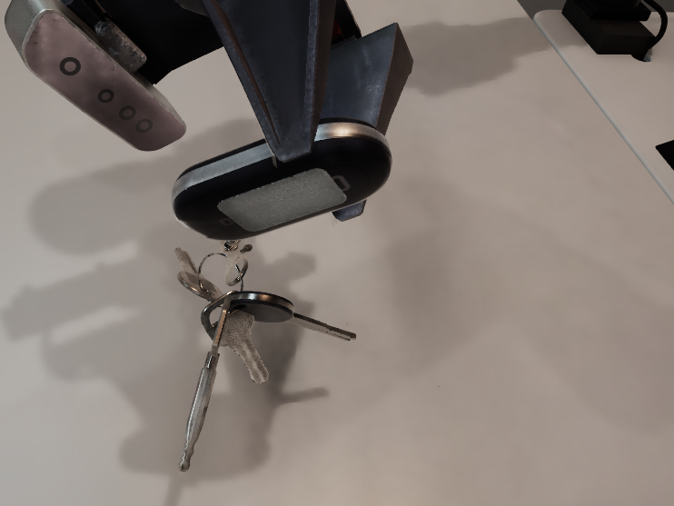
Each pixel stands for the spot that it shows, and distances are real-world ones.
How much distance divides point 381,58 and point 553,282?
0.211 meters

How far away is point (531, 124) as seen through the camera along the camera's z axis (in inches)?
18.74

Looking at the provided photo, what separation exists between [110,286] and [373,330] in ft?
0.486

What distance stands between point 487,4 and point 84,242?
1.699ft

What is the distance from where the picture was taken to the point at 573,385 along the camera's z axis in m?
0.304

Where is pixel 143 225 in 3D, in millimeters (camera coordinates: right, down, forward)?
(-119, -17, 345)

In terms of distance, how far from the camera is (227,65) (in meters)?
0.482

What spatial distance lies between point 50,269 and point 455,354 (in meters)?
0.230

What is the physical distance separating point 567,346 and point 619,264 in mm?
88

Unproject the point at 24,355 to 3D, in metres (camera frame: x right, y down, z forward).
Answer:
(-0.154, 0.051, 0.278)

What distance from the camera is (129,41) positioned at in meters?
0.214

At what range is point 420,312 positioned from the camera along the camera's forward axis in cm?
32.6

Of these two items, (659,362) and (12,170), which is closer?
(659,362)

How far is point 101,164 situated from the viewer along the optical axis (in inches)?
14.89

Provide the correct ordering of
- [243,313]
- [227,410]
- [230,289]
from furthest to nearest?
[230,289]
[227,410]
[243,313]

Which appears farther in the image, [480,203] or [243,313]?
[480,203]

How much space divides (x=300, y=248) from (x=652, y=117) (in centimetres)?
37.4

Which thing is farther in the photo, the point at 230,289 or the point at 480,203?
the point at 480,203

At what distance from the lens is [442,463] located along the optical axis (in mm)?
266

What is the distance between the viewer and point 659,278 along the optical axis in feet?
1.209

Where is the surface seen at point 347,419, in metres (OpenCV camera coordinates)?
(0.005, 0.081, 0.275)

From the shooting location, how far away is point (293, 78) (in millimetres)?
156

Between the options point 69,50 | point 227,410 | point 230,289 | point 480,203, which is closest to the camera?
point 69,50
